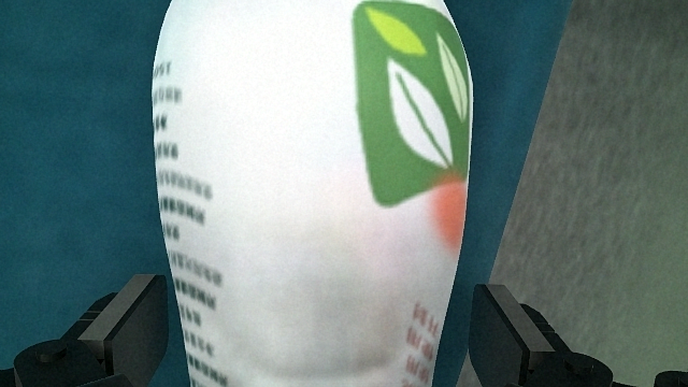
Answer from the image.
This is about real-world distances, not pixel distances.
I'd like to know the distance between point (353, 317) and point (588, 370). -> 4.3 centimeters
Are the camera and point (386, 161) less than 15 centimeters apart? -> yep
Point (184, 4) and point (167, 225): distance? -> 4.1 centimeters
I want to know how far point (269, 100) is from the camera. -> 9.1 centimeters
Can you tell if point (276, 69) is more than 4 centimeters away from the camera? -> yep
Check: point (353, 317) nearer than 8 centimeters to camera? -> nope
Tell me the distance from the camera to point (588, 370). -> 10.2 centimeters
